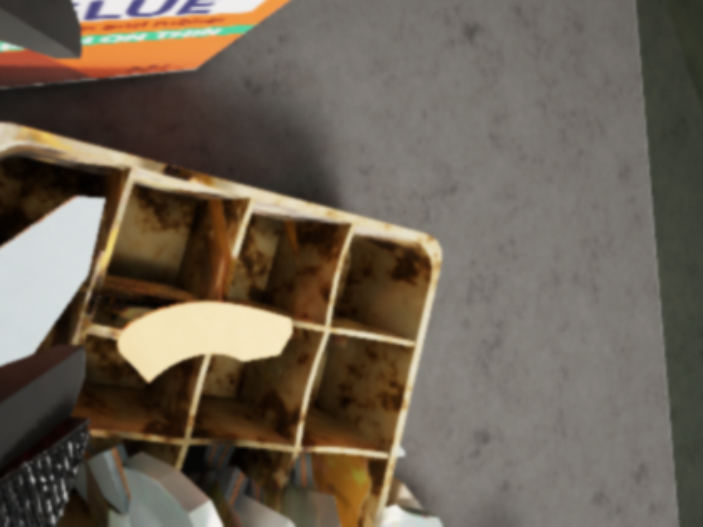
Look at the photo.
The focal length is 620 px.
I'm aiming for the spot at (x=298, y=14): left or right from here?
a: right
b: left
a: right
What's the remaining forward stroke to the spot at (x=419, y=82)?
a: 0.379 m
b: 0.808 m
a: 0.379 m
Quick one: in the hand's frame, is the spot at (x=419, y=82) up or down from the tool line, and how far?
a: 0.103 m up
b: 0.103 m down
a: 0.103 m up
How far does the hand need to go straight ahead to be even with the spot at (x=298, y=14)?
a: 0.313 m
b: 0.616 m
a: 0.313 m
